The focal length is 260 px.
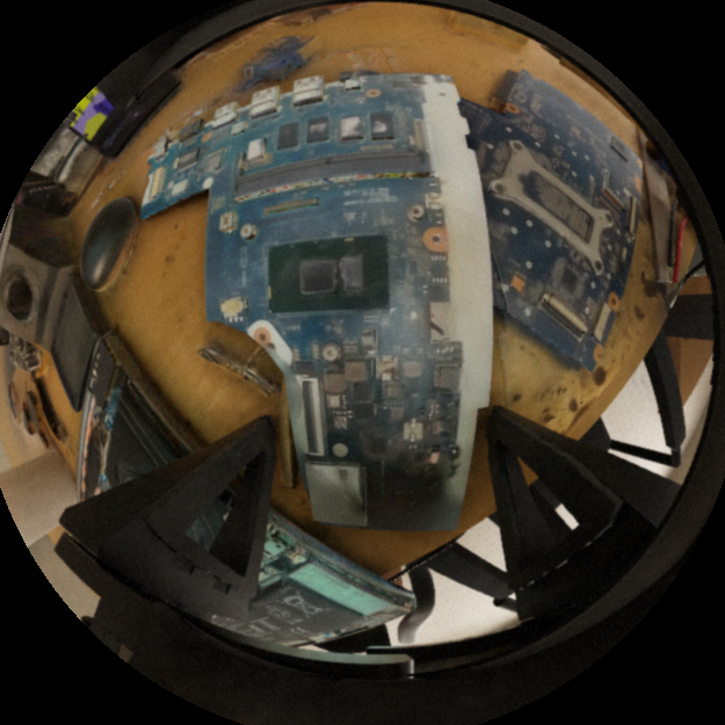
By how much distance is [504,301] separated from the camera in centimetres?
8.0

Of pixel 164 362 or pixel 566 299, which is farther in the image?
pixel 164 362

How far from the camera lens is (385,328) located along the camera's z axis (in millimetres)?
85

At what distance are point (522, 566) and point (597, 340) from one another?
8.7 centimetres

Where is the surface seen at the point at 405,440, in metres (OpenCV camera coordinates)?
(0.016, 0.028, 0.092)

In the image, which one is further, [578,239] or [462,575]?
[462,575]

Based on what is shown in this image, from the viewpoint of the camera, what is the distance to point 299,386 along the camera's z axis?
0.306 feet

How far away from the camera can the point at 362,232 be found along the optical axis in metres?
0.08

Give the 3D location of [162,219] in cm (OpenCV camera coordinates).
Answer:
(-10.2, -7.3, 9.4)

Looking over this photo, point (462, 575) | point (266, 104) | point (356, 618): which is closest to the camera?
point (266, 104)

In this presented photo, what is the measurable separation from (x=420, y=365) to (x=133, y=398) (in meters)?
0.12

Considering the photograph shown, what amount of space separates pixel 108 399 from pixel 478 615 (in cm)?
205.9

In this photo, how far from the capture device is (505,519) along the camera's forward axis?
7.0cm

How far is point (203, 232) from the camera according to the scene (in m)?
0.09

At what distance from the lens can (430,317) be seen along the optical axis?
8.1 cm

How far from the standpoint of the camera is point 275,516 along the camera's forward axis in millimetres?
102

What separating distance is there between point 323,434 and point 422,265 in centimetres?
6.8
